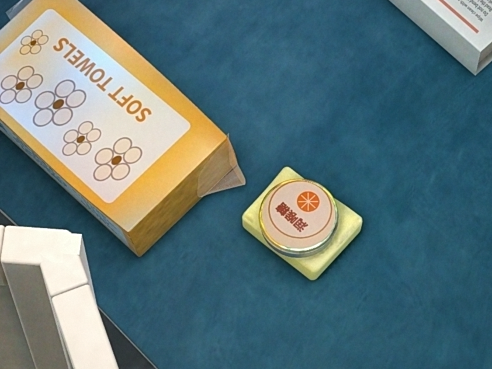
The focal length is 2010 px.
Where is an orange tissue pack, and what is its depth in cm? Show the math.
Pixel: (142, 143)
Endpoints: (2, 28), (194, 204)
Apparent span = sqrt((194 - 2)^2 + (204 - 28)^2) = 260 px
True span: about 26.1 cm
Depth = focal length * true span / apparent span = 2010 * 26.1 / 260 = 201.8 cm
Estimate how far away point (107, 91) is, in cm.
196.8
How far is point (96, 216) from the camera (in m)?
1.983
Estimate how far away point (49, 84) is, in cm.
197.1
